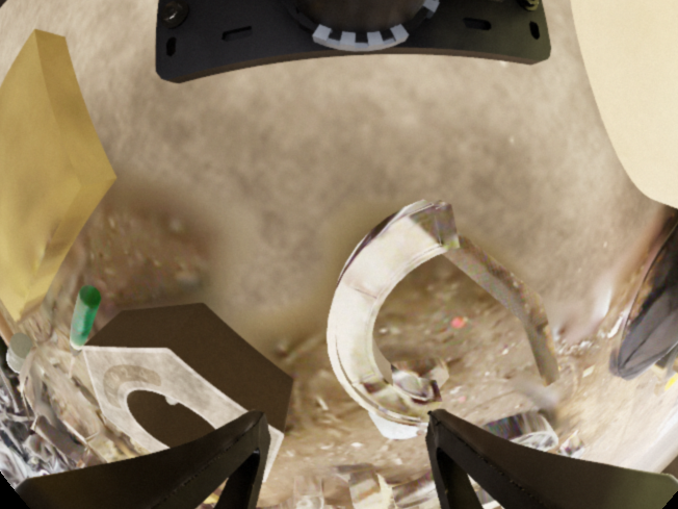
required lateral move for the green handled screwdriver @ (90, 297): Left.
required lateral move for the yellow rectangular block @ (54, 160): Left.
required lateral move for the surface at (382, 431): Right.
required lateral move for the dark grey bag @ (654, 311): Right.
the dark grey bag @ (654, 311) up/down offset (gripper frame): Down by 0.014 m.
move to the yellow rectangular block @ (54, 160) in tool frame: Left by 0.157 m; up by 0.098 m; forward by 0.025 m.
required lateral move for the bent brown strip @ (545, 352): Right.
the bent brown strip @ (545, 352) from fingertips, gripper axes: Right by 0.143 m; down by 0.031 m; forward by 0.085 m.
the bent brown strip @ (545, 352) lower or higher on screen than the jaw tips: Higher.
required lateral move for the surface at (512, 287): Right.
